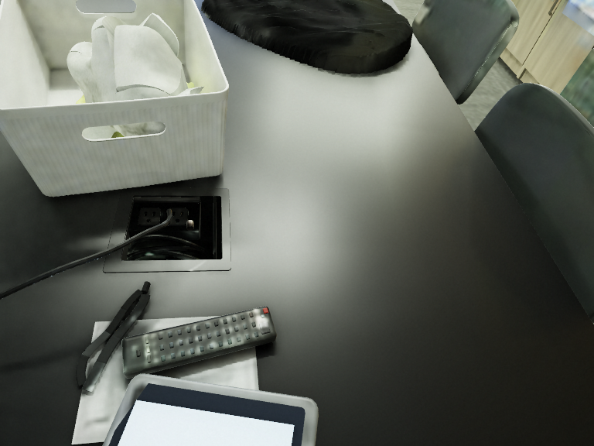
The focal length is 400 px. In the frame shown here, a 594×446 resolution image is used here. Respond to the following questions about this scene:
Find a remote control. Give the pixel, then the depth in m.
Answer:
(259, 328), 0.488 m

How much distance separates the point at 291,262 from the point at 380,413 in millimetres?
225

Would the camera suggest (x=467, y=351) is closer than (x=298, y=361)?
No

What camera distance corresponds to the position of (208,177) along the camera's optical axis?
66.6 cm

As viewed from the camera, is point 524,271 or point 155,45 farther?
point 524,271

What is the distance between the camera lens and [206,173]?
2.135ft

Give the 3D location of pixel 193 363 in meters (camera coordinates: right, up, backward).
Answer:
(-0.120, -0.163, -0.468)

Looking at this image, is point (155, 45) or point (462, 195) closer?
point (155, 45)

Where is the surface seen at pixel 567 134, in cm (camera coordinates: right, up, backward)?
(48.0, 15.7, -71.4)

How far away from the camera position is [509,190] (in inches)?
29.83

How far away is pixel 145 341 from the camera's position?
18.02 inches

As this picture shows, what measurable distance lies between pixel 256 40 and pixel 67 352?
796mm

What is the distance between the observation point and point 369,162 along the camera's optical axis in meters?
0.751

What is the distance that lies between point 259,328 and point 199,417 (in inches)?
5.03

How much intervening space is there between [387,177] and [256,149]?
243 millimetres

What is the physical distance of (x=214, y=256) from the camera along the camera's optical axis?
0.565 m

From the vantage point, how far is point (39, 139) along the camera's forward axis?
19.79 inches

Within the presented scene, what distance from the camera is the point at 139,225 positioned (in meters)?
0.589
